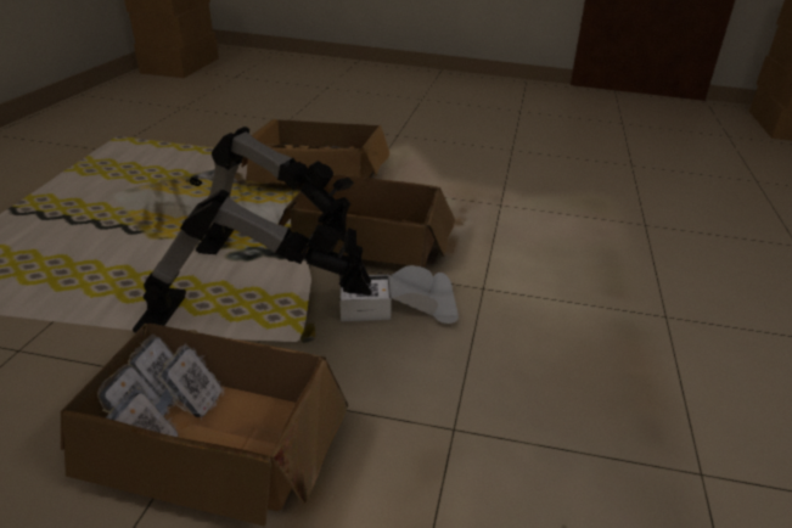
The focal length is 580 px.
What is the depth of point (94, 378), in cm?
128.7
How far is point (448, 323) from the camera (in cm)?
176.9
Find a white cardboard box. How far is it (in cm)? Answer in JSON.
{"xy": [402, 286], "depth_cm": 185.4}
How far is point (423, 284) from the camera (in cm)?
190.6
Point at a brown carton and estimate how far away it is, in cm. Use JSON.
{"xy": [274, 437], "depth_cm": 138.3}
